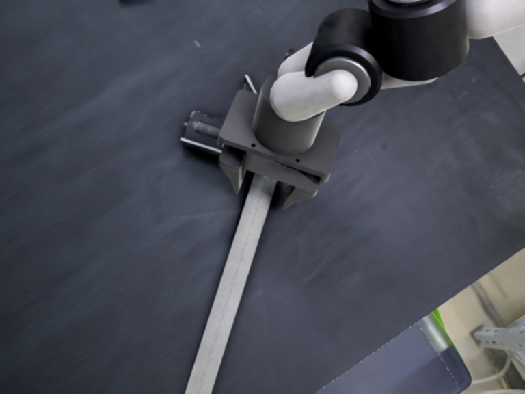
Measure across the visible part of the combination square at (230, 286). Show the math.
Actual size ≈ 2.5 cm
Edge pixels: (219, 283), (243, 290)
Size in pixels = √((243 - 219)² + (290 - 283)²) = 25 px
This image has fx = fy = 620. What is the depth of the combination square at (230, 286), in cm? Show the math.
Depth = focal length × actual size / size in pixels = 620 × 2.5 / 25 = 62.0 cm
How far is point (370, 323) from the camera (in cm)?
62.6
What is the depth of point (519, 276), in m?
1.49
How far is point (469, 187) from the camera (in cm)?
66.0
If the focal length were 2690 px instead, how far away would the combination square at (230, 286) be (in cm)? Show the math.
Depth = focal length × actual size / size in pixels = 2690 × 2.5 / 25 = 269.0 cm
